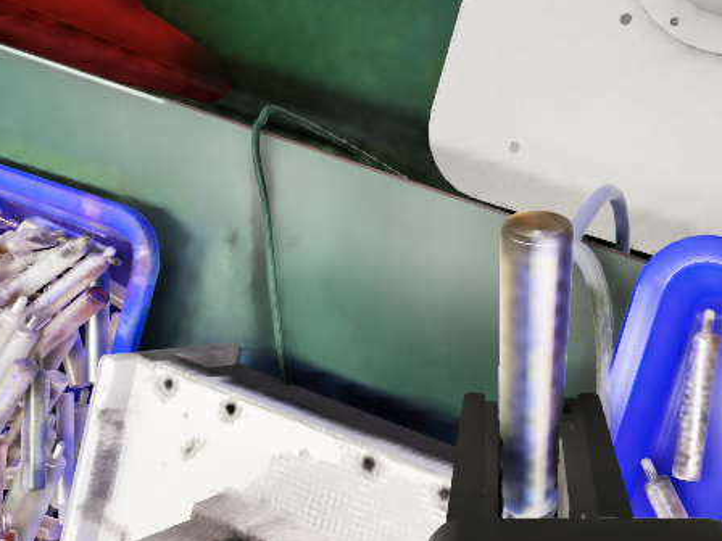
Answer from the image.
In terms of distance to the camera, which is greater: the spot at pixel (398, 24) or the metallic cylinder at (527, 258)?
The spot at pixel (398, 24)
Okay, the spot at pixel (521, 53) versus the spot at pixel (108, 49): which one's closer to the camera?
The spot at pixel (521, 53)
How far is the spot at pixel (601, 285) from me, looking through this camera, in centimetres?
Approximately 28.6 cm
